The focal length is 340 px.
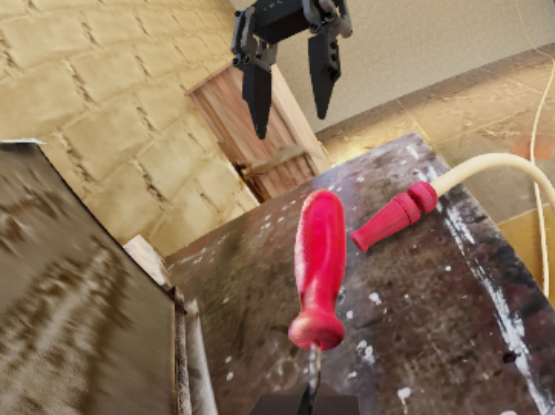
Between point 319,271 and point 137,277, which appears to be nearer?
point 319,271

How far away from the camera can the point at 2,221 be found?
202 mm

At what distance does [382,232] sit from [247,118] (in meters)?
1.26

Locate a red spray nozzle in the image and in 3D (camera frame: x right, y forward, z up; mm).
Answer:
[423, 196], at (143, 313, 13)

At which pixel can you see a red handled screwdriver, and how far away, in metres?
[324, 267], 0.145 metres

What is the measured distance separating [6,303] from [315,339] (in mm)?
186

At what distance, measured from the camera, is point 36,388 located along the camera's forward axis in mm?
134

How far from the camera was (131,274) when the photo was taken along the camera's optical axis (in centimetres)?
35.4

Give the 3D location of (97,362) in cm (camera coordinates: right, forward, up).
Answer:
(-13.1, 19.9, -10.1)

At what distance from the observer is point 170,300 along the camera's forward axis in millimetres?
402

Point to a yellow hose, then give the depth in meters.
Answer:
[477,166], 0.318 meters

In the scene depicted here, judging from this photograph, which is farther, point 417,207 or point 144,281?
point 144,281

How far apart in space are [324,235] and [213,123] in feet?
4.76

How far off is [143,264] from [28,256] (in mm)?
379

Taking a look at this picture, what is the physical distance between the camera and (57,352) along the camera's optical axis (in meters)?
0.17

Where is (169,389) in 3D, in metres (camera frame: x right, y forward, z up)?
(-0.096, 0.246, -0.147)

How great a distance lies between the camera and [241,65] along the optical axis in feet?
0.84

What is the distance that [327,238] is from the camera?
0.511 feet

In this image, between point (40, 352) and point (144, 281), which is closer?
point (40, 352)

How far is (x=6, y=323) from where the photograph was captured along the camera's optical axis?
0.15 m
